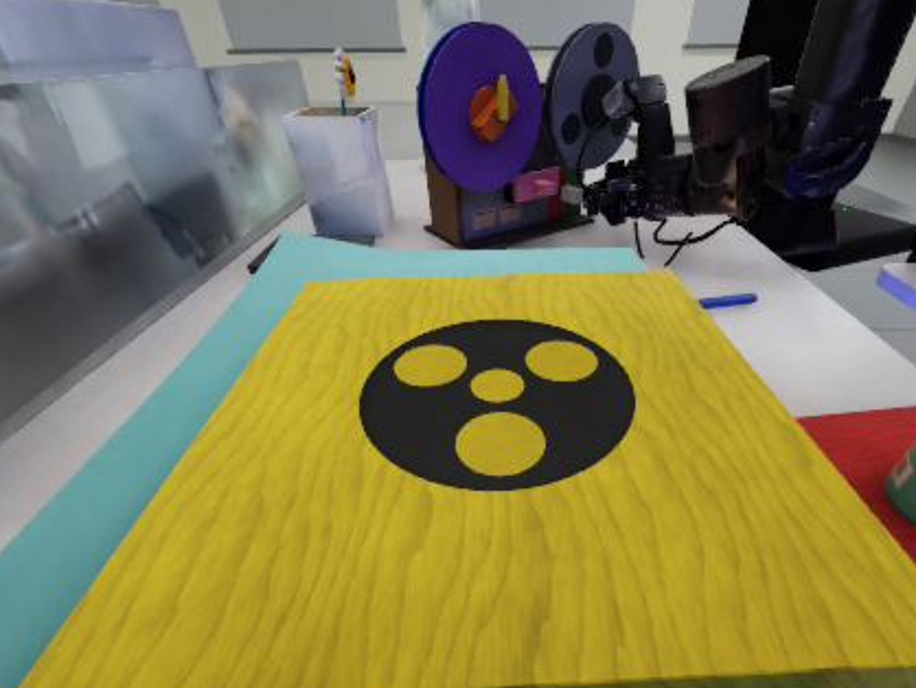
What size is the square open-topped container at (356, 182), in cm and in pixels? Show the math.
True size ≈ 14.8 cm
Opposite edges: (327, 107), (350, 233)
Apparent size = √((350 − 327)² + (233 − 107)²) = 128 px
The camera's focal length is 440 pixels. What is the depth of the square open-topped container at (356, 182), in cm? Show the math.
Distance from the camera = focal length × true size / apparent size = 440 × 14.8 / 128 = 50.9 cm
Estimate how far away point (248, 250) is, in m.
0.507
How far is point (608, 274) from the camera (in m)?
0.166
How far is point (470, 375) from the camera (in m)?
0.117
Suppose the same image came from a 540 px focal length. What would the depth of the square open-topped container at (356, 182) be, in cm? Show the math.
Distance from the camera = focal length × true size / apparent size = 540 × 14.8 / 128 = 62.4 cm
